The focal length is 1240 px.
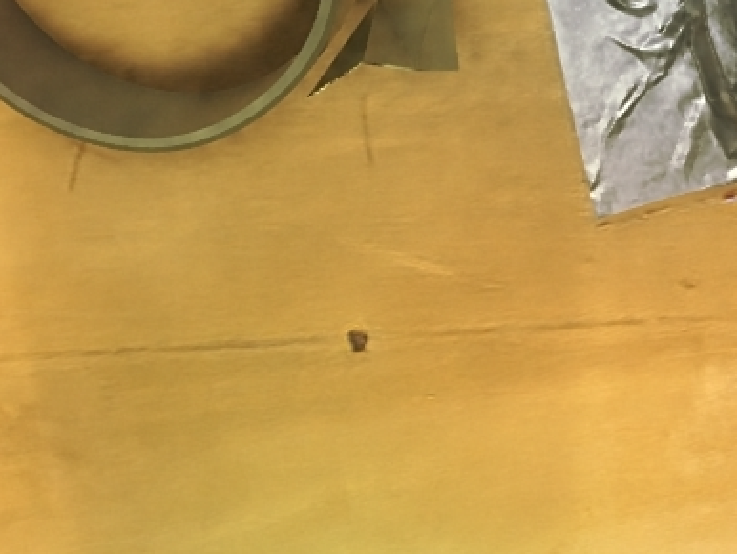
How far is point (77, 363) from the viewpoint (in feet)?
0.997

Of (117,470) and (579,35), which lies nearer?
(579,35)

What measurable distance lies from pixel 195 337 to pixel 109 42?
0.074 meters

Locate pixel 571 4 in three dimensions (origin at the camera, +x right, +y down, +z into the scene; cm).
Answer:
(4.1, -5.6, 24.9)

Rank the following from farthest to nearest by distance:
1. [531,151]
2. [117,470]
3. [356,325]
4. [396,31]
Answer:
[117,470] → [356,325] → [531,151] → [396,31]

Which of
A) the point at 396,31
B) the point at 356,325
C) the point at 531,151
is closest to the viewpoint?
the point at 396,31

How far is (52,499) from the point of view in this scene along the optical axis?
1.071ft

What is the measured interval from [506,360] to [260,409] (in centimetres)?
6.2

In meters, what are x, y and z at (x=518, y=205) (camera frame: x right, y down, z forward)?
(0.033, -0.016, 0.274)

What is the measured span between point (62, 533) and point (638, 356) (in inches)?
6.15

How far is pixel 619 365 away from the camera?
0.295m

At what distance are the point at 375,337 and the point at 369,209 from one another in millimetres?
34

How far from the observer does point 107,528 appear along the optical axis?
1.085 feet

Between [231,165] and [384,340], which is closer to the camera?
[231,165]

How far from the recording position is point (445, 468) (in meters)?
0.315

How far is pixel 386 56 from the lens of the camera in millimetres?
226

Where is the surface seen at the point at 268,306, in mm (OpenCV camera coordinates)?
(-23, 7, 292)

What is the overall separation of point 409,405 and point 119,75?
10.5cm

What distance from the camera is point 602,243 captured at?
0.912ft

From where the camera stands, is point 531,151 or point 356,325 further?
point 356,325

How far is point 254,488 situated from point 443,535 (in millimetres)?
51

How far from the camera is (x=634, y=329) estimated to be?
29.0 cm

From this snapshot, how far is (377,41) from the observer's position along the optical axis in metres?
0.229
